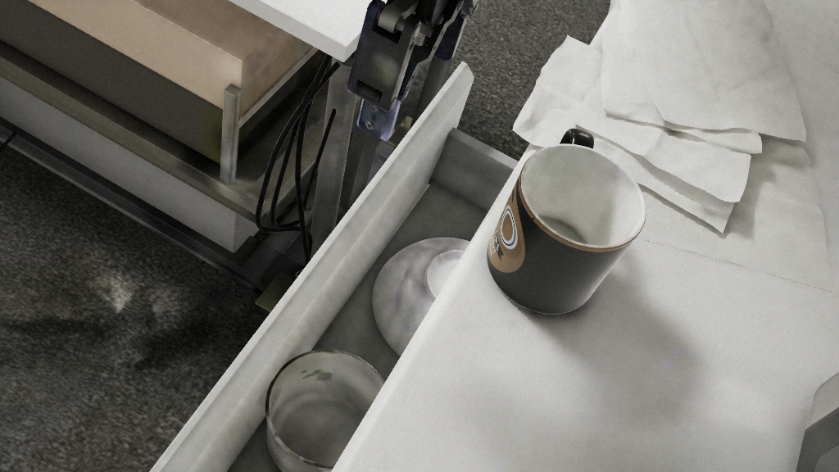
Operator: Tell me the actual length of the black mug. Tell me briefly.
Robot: Estimated 12.4 centimeters.
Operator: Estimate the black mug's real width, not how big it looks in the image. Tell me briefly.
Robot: Best guess: 8.7 centimeters.
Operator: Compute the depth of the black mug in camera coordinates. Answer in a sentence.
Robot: The camera is 55.6 centimeters from the black mug.
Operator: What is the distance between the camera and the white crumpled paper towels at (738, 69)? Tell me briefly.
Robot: Roughly 80.8 centimeters from the viewpoint.
